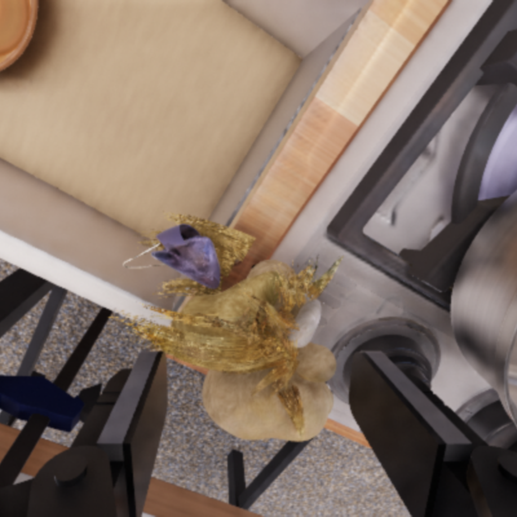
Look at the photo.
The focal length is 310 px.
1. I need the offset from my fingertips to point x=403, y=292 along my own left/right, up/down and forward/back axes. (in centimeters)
6.2 centimetres to the right, then 1.6 centimetres up, then 3.5 centimetres forward
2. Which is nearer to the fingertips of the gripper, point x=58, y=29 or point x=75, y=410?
point x=75, y=410
